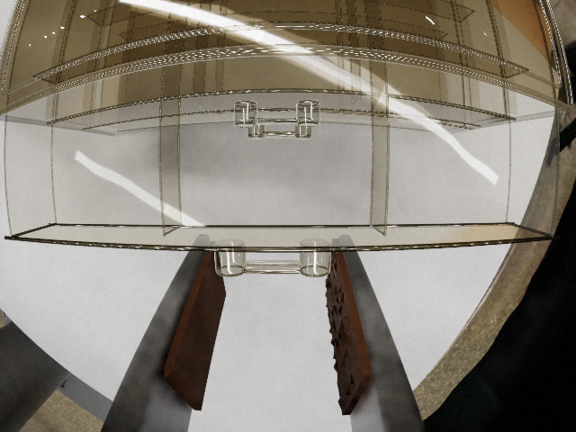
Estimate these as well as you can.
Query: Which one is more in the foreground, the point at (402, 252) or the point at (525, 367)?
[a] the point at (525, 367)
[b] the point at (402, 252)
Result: b
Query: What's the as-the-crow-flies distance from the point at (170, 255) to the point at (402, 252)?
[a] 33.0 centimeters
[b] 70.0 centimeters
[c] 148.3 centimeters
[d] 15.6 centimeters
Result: d
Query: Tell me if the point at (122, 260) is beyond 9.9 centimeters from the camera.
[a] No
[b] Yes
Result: b
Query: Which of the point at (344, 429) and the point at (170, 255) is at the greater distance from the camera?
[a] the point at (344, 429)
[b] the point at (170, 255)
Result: a
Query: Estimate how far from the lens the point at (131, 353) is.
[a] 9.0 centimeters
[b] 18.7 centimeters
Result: b
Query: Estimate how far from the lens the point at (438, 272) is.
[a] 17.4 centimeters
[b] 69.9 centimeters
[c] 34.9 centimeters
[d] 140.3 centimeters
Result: a
